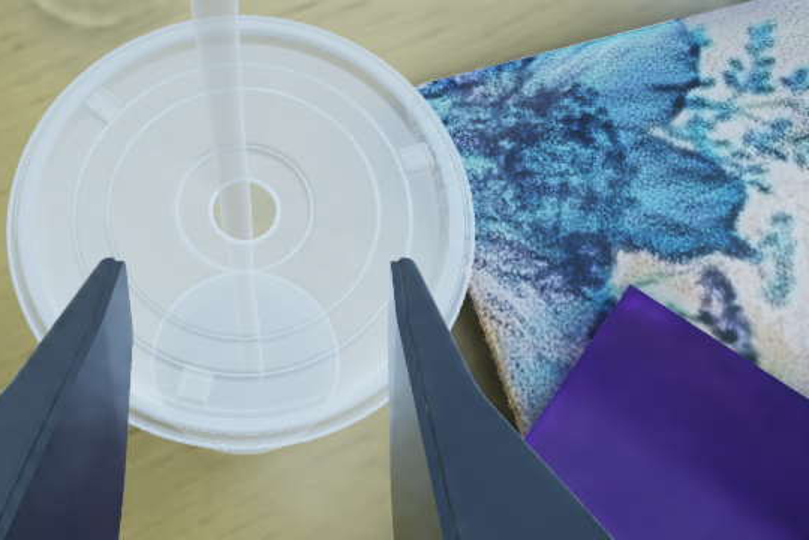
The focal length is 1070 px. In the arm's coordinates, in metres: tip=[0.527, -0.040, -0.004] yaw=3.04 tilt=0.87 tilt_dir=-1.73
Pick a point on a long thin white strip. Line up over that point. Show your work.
Long thin white strip: at (226, 68)
Where the gripper would land: (255, 422)
Error right in the image ~ -0.005 m
Error up in the image ~ 0.043 m
Image right, in the arm's axes = (cos(yaw), sin(yaw)) = (cos(3.04), sin(3.04)) = (-0.995, 0.101)
Image up, in the arm's axes = (-sin(yaw), cos(yaw)) = (-0.101, -0.995)
Move = error right * image right + error up * image up = -0.005 * (-0.995, 0.101) + 0.043 * (-0.101, -0.995) = (0.001, -0.043) m
Goal = tip + move = (0.527, -0.040) + (0.001, -0.043) = (0.528, -0.083) m
Length of the move = sqrt(0.001**2 + (-0.043)**2) = 0.043 m
Lined up before the move (within 0.02 m)? 0.043 >= 0.02, so no
